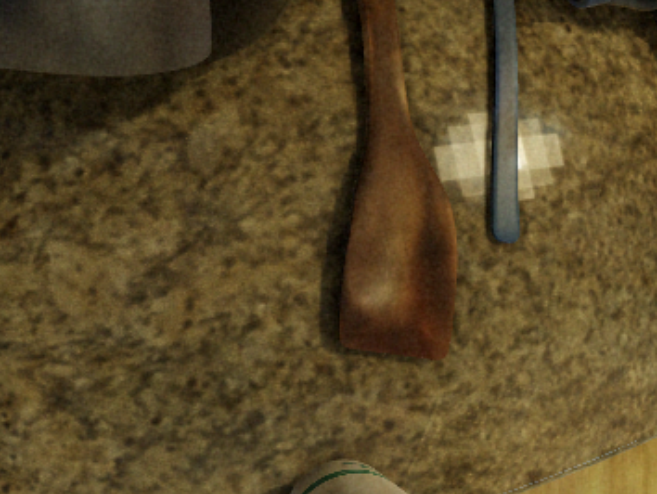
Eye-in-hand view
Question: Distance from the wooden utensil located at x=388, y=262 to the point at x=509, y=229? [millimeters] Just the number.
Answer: 80

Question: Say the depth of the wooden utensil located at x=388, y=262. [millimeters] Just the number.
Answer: 293

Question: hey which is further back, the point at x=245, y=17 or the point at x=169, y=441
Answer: point at x=169, y=441

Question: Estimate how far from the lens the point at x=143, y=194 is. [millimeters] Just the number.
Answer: 280

